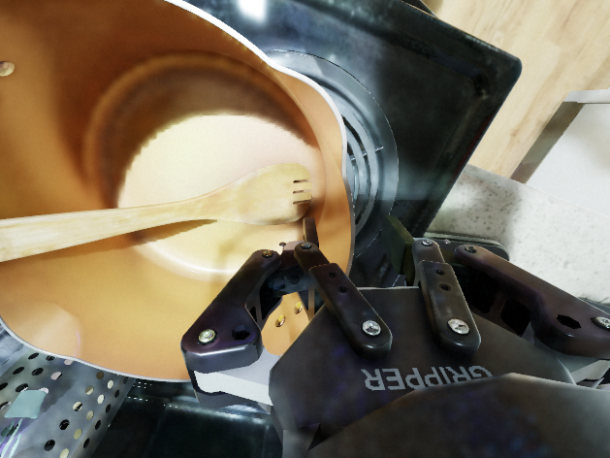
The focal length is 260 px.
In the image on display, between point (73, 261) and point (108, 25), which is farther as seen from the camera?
point (73, 261)

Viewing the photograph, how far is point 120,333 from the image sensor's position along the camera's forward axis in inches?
7.91

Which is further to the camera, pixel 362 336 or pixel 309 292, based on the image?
pixel 309 292

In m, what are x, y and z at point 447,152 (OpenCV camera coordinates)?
(0.144, -0.077, 0.259)

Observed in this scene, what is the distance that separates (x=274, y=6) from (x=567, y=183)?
1305 mm

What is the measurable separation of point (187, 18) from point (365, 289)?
0.452 feet

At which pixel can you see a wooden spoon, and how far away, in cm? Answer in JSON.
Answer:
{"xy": [269, 201], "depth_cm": 23.4}

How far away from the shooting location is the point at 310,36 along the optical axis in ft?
0.71

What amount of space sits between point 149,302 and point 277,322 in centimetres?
12.6

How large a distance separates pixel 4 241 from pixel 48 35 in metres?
0.11

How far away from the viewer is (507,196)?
0.33m

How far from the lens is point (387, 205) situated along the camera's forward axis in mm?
281

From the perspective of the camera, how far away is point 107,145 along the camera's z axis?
230mm

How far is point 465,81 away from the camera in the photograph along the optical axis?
0.772ft

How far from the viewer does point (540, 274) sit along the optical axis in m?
0.39

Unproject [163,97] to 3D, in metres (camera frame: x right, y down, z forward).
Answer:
(-0.121, -0.112, 0.218)

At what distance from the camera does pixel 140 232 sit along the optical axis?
10.57 inches

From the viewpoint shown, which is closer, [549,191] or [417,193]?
[417,193]
